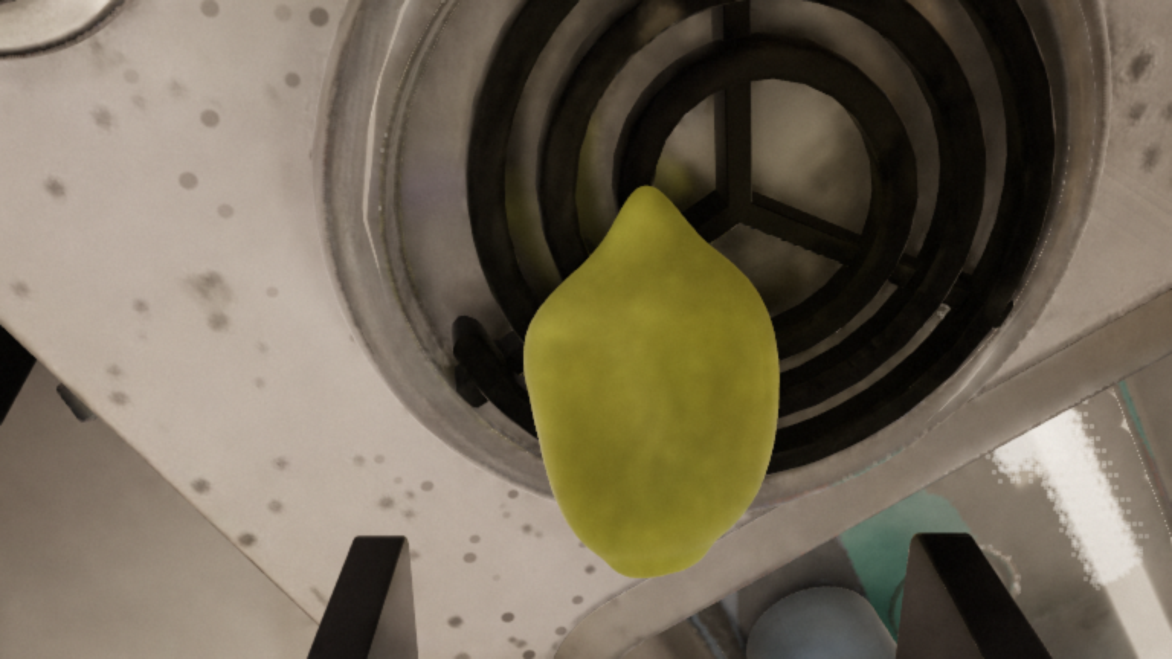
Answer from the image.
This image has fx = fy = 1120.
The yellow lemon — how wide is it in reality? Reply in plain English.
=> It's about 0.041 meters across.
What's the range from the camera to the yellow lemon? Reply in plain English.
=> Around 0.151 meters.
